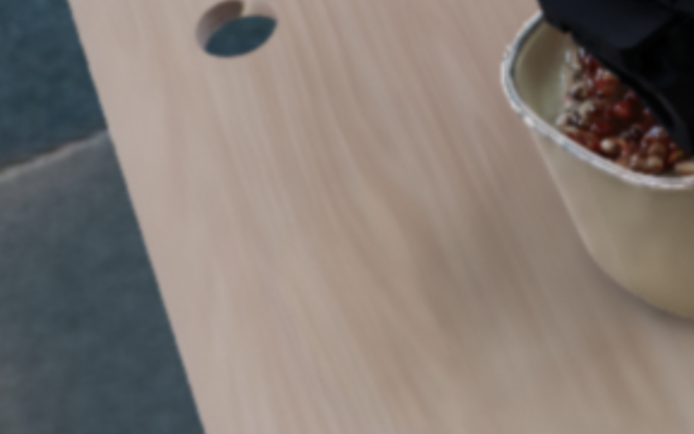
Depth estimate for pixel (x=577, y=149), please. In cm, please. Estimated at 105.7 cm.
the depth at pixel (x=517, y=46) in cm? Estimated at 110.8 cm.
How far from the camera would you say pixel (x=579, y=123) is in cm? Looks like 109.9 cm.
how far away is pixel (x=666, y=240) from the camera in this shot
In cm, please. Roughly 108.0 cm from the viewpoint.
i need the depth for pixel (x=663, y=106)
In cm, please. I'd say 104.3 cm.
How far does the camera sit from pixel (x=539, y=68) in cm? Maybe 112.0 cm.
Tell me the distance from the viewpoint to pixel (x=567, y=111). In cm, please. Somewhere near 111.9 cm.
